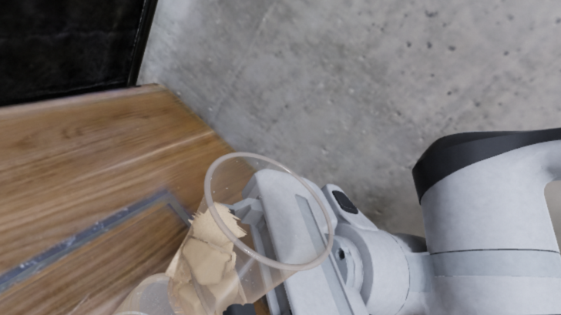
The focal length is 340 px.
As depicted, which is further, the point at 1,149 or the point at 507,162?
the point at 1,149

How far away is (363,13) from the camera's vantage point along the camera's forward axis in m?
0.55

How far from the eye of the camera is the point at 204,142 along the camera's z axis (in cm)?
69.4

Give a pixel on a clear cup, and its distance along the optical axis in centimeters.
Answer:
(249, 274), 19.7 centimeters

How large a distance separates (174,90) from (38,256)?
18.66 inches

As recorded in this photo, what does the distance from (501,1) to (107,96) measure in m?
0.65

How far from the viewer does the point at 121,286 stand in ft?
1.31

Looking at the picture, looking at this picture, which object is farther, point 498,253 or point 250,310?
point 498,253

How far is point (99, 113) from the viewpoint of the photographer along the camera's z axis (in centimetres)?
58.7

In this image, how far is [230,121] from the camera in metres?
0.72

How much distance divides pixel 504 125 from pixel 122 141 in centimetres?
60.0

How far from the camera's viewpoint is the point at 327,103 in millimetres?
614

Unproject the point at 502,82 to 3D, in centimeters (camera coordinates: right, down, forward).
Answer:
(30.9, -10.6, 49.7)

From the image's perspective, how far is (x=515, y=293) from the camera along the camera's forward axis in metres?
0.26

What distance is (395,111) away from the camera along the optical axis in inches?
22.38

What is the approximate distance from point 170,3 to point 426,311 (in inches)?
27.71

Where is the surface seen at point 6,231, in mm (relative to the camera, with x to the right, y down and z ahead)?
(-320, 86, 370)

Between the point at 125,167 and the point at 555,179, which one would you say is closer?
the point at 555,179
